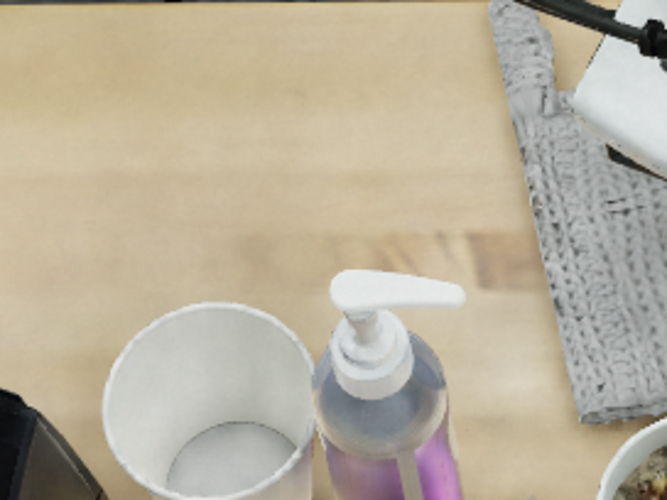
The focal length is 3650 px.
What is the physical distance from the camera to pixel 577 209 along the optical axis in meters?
1.426

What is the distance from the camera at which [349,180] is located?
1.450 metres

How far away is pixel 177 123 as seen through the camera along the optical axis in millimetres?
1468

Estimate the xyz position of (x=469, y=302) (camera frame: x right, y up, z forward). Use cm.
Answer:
(5.3, -2.1, 142.1)

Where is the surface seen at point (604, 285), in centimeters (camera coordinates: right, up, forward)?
(10.5, -1.4, 141.0)

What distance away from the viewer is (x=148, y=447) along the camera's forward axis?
136.8 cm

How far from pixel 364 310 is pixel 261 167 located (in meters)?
0.273

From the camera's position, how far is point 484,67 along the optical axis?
1.467 m

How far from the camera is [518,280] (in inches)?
56.04

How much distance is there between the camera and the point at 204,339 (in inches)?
53.07

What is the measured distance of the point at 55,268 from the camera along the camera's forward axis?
1444 millimetres

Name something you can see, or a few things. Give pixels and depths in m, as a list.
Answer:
- white paper cup [234, 442]: 1.397 m
